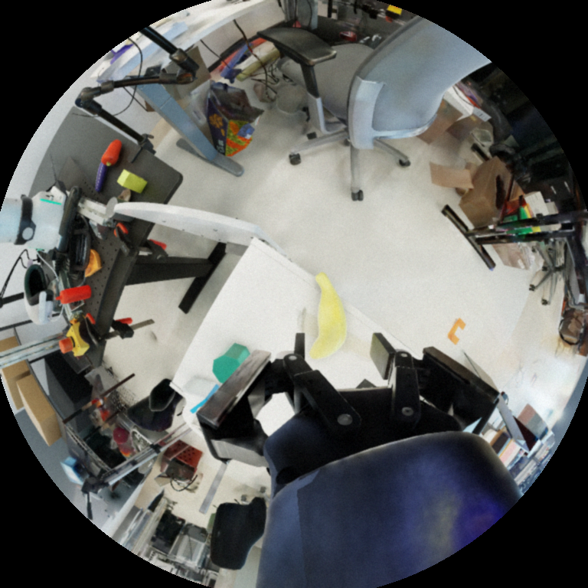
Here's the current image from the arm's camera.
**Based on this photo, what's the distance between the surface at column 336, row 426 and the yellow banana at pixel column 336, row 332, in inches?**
about 5.9 in

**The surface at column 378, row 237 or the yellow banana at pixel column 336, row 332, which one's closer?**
the yellow banana at pixel column 336, row 332

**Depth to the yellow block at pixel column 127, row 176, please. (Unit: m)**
about 0.276 m

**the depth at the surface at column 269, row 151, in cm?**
about 98.1 cm

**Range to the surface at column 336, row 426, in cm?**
about 6.2 cm

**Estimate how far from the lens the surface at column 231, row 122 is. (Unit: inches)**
about 25.4 in

